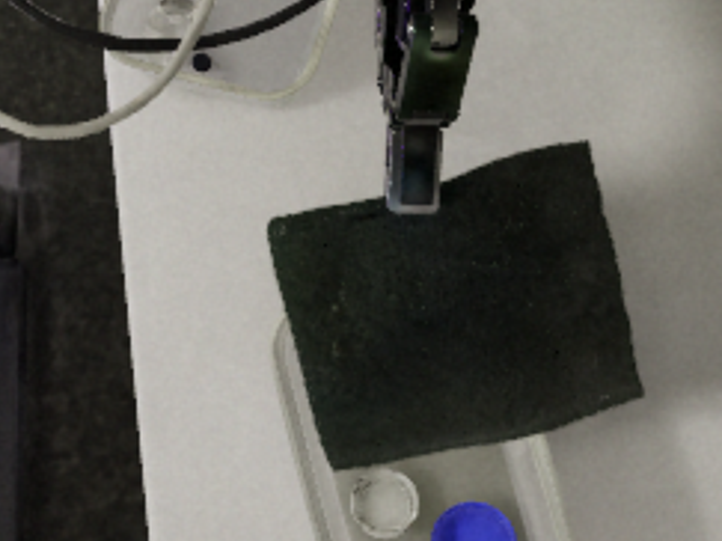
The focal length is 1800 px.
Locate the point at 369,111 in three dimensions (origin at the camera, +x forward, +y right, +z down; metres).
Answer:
(0.946, 0.005, -0.083)

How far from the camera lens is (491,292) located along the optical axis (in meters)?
0.798

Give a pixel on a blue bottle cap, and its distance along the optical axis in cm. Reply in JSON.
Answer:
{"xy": [470, 539], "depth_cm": 87.3}

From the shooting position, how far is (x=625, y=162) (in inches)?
36.75

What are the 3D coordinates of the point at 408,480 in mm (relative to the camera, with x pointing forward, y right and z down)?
(874, 22, 100)

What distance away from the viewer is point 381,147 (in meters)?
0.940

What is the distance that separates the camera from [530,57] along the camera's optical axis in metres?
0.953

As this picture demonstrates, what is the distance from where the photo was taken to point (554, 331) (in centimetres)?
80.9

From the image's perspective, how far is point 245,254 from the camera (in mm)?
924

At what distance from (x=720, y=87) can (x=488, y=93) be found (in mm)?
117

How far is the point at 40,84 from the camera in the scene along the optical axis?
6.366ft

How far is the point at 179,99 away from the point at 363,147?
0.333ft

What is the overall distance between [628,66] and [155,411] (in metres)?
0.302

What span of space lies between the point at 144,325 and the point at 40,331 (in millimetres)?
967

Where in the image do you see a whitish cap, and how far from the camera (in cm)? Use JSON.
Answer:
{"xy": [378, 506], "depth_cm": 87.9}

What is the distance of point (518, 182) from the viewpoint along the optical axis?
79.4 cm
